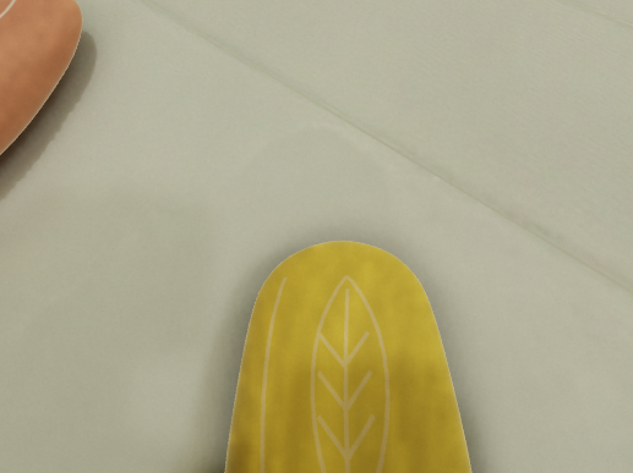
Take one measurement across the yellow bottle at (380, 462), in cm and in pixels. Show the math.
True size ≈ 4.2 cm
Opposite edges: (226, 462), (469, 462)
Size in the image = 469 - 226 = 243 px
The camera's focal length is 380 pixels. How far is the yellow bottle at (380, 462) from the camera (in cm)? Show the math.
Distance from the camera = focal length * true size / size in the image = 380 * 4.2 / 243 = 6.6 cm
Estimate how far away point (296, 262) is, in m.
0.086
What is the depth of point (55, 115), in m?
0.128
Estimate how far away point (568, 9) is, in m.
0.149
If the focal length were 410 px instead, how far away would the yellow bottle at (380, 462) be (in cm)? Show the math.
Distance from the camera = focal length * true size / size in the image = 410 * 4.2 / 243 = 7.1 cm
